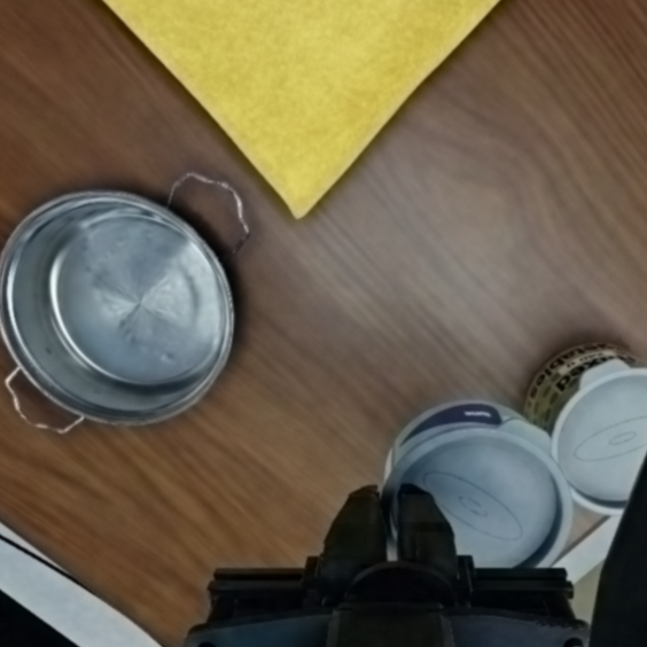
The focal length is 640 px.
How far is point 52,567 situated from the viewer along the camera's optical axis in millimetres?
1147

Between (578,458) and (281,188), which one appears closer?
(578,458)

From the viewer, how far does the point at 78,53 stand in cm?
29.2

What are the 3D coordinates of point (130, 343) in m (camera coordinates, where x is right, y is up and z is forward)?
(-0.089, -0.011, 0.310)

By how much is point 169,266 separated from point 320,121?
0.09 m

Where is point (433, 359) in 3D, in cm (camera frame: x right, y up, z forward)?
(5.3, -1.8, 30.0)

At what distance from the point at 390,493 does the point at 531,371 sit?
125mm

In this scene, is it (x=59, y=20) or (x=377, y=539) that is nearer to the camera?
(x=377, y=539)

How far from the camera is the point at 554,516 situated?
207 millimetres

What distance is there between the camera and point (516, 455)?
0.20 meters

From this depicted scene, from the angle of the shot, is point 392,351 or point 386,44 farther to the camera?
point 392,351

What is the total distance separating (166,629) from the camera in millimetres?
338

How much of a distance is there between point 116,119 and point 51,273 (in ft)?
0.24

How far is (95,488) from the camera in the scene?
32.6 cm

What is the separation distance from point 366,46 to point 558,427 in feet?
0.57

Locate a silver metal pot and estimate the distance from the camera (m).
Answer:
(132,330), 0.309 m

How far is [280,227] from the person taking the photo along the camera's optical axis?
0.30 m

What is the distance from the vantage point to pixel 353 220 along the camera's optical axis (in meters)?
0.29
